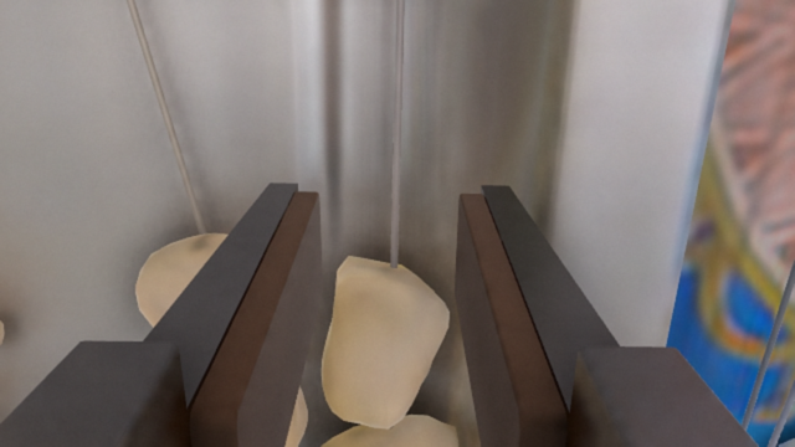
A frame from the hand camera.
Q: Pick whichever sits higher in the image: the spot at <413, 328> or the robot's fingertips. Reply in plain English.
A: In the image, the robot's fingertips appear higher than the spot at <413, 328>.
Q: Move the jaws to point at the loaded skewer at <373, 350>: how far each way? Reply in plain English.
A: 0.004 m to the left and 0.041 m down, then it's aligned.
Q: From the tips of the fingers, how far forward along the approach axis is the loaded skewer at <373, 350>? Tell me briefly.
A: 0.038 m from the fingertips.
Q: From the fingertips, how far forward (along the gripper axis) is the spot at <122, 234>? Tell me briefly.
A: About 0.054 m, forward only.
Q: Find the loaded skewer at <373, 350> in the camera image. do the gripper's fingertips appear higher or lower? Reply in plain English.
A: In the camera image, the gripper's fingertips appear higher than the loaded skewer at <373, 350>.
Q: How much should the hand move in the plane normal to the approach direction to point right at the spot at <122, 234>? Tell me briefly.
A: Go 0.062 m to the left and 0.021 m down.
